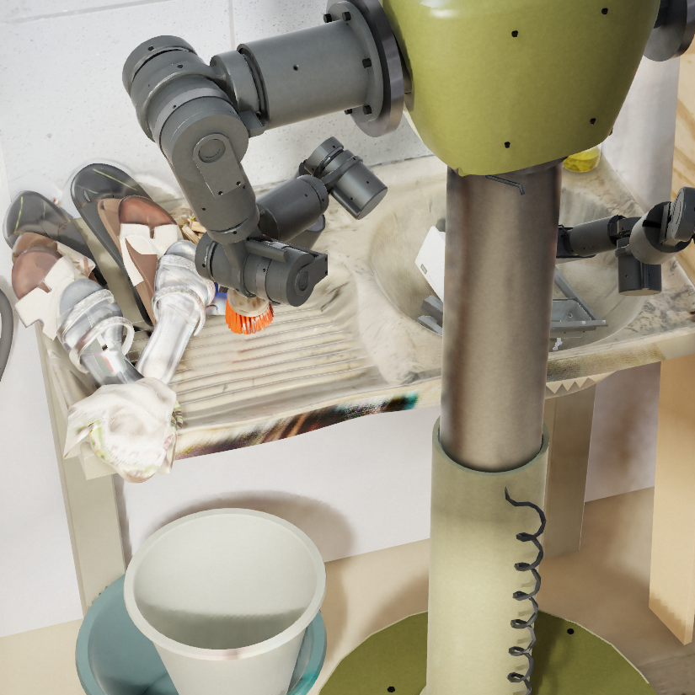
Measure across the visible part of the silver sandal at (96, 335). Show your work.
True size ≈ 9.6 cm
Edge pixels: (68, 352), (126, 318)
Size in the image = √((126 − 68)² + (352 − 318)²) = 67 px
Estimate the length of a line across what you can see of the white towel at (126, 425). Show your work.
True size ≈ 15.5 cm
Edge pixels: (67, 411), (176, 438)
Size in the image = √((176 − 67)² + (438 − 411)²) = 112 px
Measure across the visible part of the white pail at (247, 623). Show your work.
True size ≈ 35.0 cm
Edge pixels: (184, 516), (287, 690)
Size in the image = √((287 − 184)² + (690 − 516)²) = 202 px
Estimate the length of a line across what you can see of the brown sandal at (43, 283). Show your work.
True size ≈ 11.7 cm
Edge pixels: (21, 322), (61, 253)
Size in the image = √((61 − 21)² + (322 − 253)²) = 80 px
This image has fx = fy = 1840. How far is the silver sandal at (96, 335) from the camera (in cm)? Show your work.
Depth = focal length × true size / size in the image = 1840 × 9.6 / 67 = 263.6 cm
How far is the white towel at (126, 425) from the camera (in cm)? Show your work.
Depth = focal length × true size / size in the image = 1840 × 15.5 / 112 = 254.6 cm
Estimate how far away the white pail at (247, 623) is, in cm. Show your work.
Depth = focal length × true size / size in the image = 1840 × 35.0 / 202 = 318.8 cm
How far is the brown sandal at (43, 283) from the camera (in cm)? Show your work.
Depth = focal length × true size / size in the image = 1840 × 11.7 / 80 = 269.1 cm
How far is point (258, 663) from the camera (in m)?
3.038
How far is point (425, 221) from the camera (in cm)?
300.1
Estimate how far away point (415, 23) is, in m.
1.908
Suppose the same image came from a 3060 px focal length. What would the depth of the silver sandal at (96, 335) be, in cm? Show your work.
Depth = focal length × true size / size in the image = 3060 × 9.6 / 67 = 438.4 cm
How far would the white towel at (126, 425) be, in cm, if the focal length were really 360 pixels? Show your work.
Depth = focal length × true size / size in the image = 360 × 15.5 / 112 = 49.8 cm
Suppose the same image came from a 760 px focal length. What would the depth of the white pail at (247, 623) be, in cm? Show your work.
Depth = focal length × true size / size in the image = 760 × 35.0 / 202 = 131.7 cm
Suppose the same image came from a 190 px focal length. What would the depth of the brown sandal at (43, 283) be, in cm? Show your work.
Depth = focal length × true size / size in the image = 190 × 11.7 / 80 = 27.8 cm
